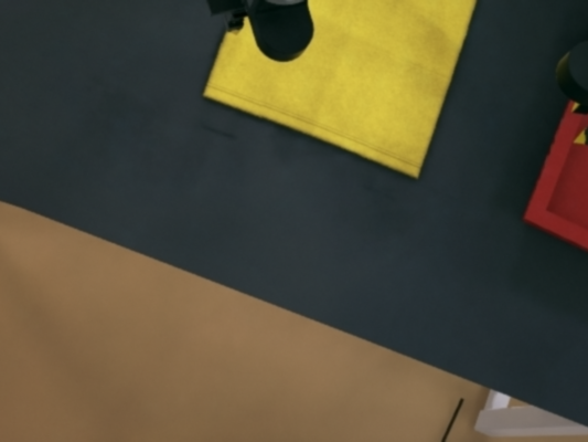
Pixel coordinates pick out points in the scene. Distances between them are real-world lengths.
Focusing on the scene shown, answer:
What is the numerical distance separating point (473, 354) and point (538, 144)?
29.6cm

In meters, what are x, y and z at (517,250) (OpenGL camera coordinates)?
(0.293, -0.038, -1.701)

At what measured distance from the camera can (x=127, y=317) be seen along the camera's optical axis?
2337 millimetres

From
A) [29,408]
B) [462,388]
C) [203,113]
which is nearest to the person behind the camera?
[203,113]

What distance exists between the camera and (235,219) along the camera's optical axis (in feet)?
5.378

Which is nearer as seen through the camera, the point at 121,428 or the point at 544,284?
the point at 544,284

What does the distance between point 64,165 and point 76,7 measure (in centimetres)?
20.6

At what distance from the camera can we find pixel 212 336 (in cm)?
235.9

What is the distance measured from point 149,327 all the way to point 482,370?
842mm

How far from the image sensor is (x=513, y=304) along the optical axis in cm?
168.8

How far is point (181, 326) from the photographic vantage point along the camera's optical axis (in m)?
2.352

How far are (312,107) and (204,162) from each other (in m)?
0.159

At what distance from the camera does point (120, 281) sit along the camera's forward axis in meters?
2.346

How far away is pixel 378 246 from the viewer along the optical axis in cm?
166.8

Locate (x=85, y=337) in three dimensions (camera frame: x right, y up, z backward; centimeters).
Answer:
(-37.2, -20.8, -231.7)

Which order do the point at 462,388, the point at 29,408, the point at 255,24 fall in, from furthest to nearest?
the point at 462,388 → the point at 29,408 → the point at 255,24

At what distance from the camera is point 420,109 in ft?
5.591

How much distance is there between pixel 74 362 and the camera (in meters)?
2.306

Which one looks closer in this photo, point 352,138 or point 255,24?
point 255,24

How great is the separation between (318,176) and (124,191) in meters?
0.249

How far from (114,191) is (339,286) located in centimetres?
30.8

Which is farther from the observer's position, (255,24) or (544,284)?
(544,284)

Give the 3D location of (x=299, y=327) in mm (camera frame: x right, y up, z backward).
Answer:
(10, -196, -2392)
